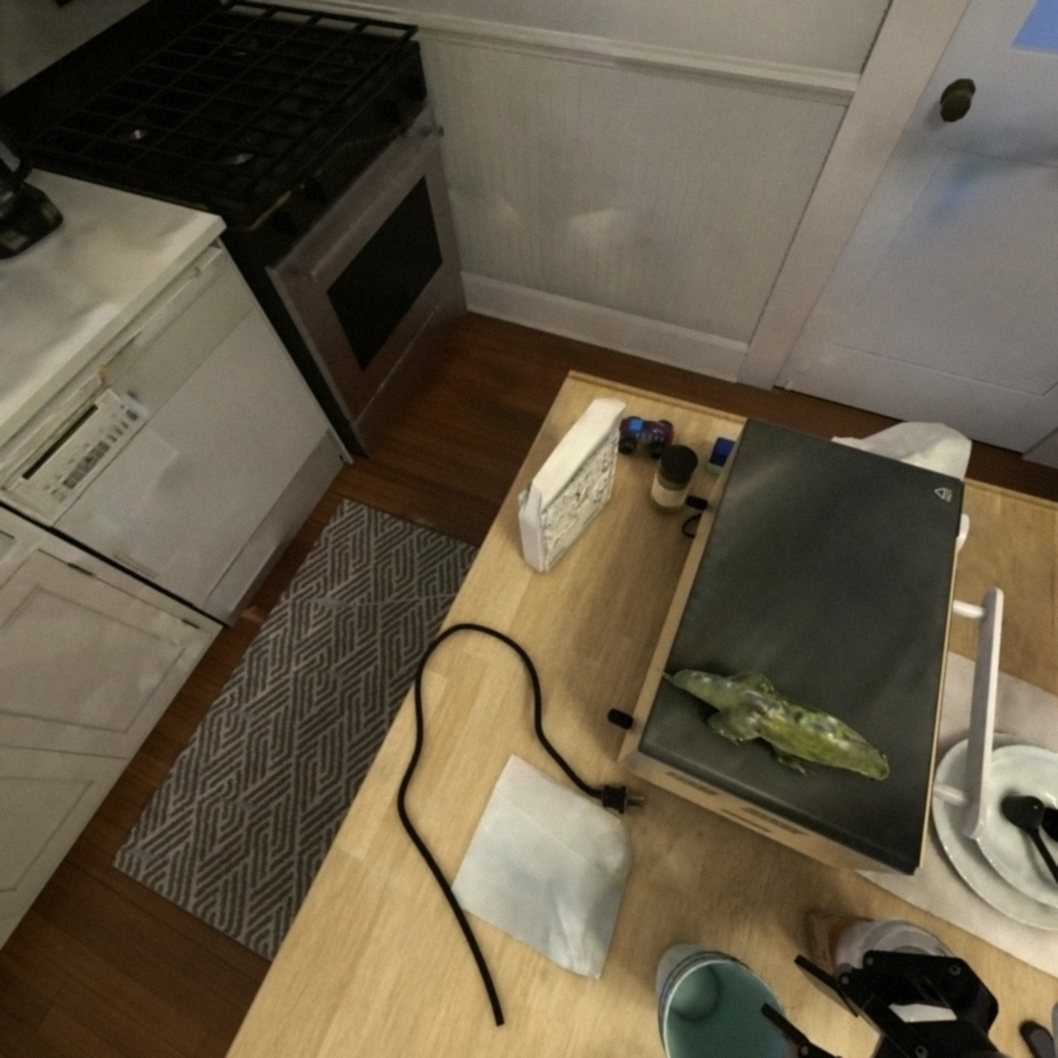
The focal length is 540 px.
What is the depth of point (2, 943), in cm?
124.8
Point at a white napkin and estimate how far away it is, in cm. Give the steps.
Position in the image: (571, 883)
Edges: (478, 825), (618, 908)
Size in pixels = √((618 − 478)² + (908 − 825)²) = 163 px
Physical size ≈ 16.2 cm
Distance from the camera = focal length × physical size ÷ size in pixels = 540 × 16.2 ÷ 163 = 53.7 cm
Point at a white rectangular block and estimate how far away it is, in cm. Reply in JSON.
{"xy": [572, 517], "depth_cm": 67.4}
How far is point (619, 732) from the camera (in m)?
0.625
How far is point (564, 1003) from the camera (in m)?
0.517
